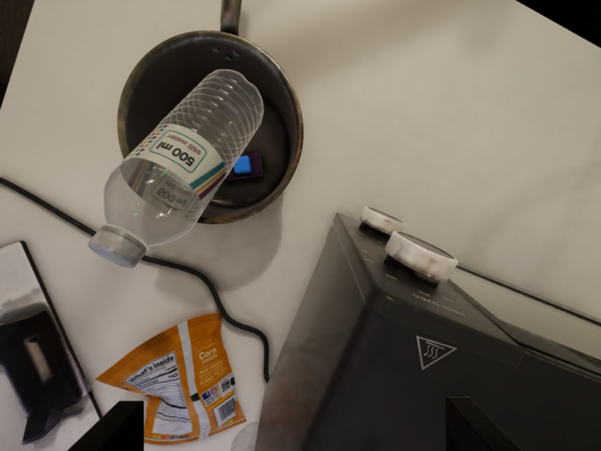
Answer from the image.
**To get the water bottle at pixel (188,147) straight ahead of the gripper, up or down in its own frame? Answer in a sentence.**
For pointing at the water bottle at pixel (188,147), the required vertical shift in the gripper's own frame is up.

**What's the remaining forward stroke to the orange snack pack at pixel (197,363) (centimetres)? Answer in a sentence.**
In the gripper's forward direction, the gap from the tips to the orange snack pack at pixel (197,363) measures 23.0cm.

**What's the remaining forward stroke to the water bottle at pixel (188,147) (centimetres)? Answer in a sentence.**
In the gripper's forward direction, the gap from the tips to the water bottle at pixel (188,147) measures 9.7cm.

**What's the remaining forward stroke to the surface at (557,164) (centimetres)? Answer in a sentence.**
In the gripper's forward direction, the gap from the tips to the surface at (557,164) measures 22.0cm.

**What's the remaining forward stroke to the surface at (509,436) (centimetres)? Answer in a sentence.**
In the gripper's forward direction, the gap from the tips to the surface at (509,436) measures 3.6cm.

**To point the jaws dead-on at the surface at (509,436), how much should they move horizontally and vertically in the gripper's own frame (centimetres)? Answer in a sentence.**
To center the surface at (509,436) on the tool axis, the gripper moves 9.8cm right and 3.6cm down.

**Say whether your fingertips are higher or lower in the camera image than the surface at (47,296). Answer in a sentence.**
The fingertips are lower in the camera image.

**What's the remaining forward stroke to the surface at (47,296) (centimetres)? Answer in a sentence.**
In the gripper's forward direction, the gap from the tips to the surface at (47,296) measures 23.3cm.

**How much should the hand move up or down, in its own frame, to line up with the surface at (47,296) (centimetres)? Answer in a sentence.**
The up/down move of the end effector in its own frame that lines it up with the surface at (47,296) is 1.9cm down.

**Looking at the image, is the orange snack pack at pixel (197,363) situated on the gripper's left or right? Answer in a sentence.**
In this image, the orange snack pack at pixel (197,363) sits on the gripper's left.

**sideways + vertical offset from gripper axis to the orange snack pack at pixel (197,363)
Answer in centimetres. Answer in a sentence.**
The alignment correction needed for the orange snack pack at pixel (197,363) in the tool frame is 12.0cm left and 9.7cm down.

